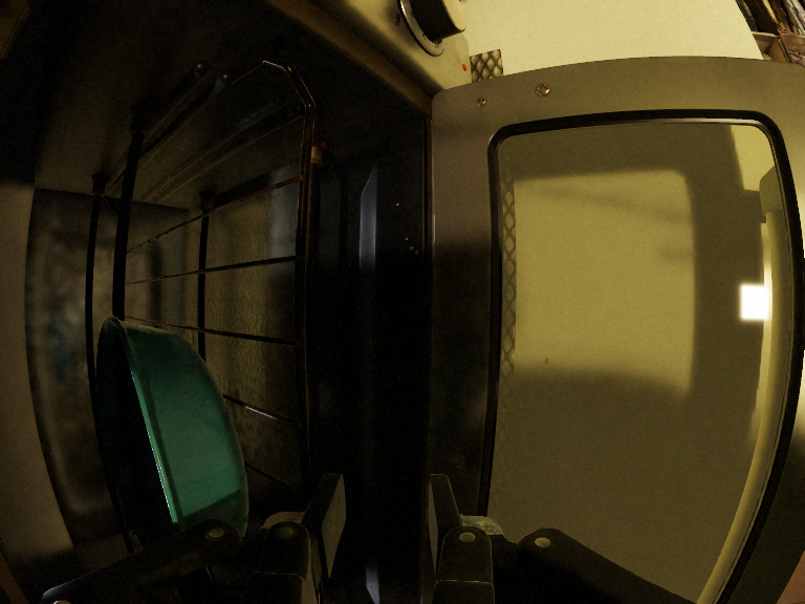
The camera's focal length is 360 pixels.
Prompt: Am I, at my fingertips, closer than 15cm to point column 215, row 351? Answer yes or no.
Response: No

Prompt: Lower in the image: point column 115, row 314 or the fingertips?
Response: The fingertips are lower in the image.

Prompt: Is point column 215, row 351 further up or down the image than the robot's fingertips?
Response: In the image, point column 215, row 351 appears further up.

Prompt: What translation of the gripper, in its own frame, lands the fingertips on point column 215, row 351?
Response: It's 15.6cm to the left, 3.2cm up and 15.8cm forward.

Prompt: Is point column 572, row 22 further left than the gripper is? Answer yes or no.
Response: No

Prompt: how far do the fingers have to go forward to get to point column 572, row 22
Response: About 5.2cm.

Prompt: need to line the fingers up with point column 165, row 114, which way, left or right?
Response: left

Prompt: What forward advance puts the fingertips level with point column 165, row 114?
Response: 0.8cm in the pointing direction.

